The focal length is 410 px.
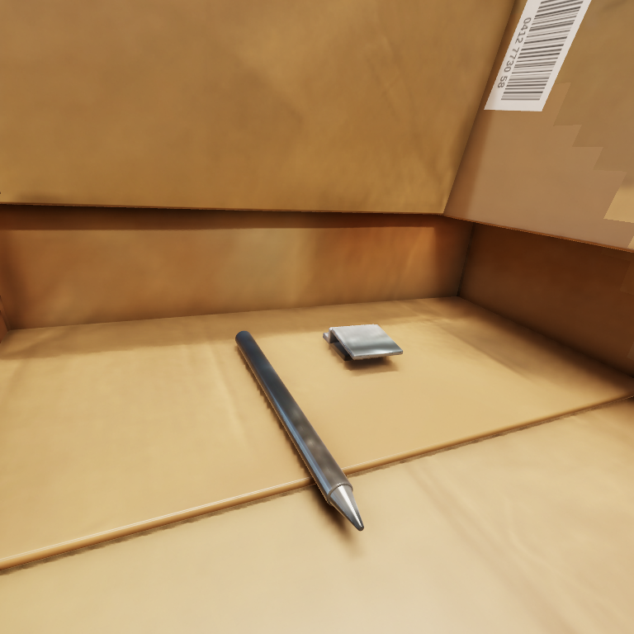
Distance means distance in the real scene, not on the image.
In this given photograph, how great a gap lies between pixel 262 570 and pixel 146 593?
32 millimetres

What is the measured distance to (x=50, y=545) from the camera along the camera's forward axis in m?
0.12

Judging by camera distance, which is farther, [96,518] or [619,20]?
[619,20]

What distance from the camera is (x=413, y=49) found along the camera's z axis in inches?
10.85

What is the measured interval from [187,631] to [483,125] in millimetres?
338

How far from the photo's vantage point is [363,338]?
24.2 centimetres

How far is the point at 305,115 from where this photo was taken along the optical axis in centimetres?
26.1

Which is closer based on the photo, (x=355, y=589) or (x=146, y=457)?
(x=355, y=589)

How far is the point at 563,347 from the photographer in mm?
291

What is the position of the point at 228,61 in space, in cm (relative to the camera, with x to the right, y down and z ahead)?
(-5.0, -14.4, 23.3)

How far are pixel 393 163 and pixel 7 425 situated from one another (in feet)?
0.89

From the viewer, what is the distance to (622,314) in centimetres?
25.7

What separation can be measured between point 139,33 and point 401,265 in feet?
0.76

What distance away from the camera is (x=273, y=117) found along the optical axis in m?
0.25

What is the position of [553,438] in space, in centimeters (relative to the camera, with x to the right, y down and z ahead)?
(11.2, 5.8, 19.5)

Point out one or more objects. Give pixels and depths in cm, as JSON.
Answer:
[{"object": "metal bracket", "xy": [351, 343], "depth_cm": 23.5}, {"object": "writing utensil", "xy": [289, 413], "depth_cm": 17.3}]

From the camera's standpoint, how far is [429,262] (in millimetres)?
354

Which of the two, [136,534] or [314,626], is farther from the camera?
[136,534]
